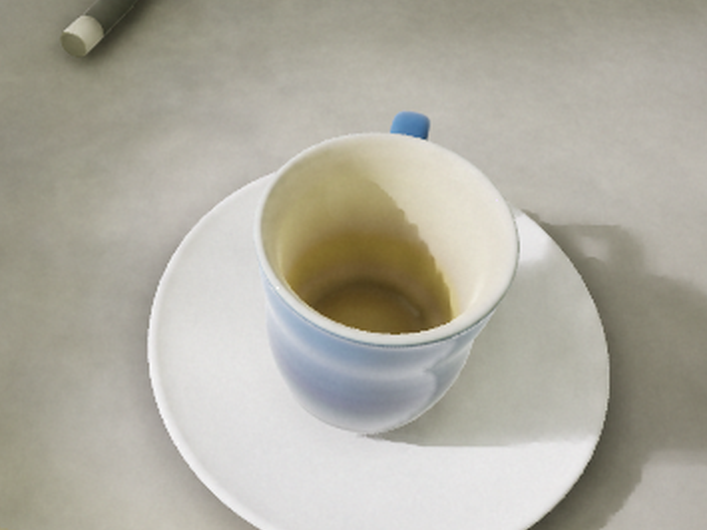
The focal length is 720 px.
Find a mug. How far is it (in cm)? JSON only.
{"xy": [371, 327], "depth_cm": 22.4}
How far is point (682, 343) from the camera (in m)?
0.236
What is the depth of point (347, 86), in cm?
30.9
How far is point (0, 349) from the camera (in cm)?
24.4
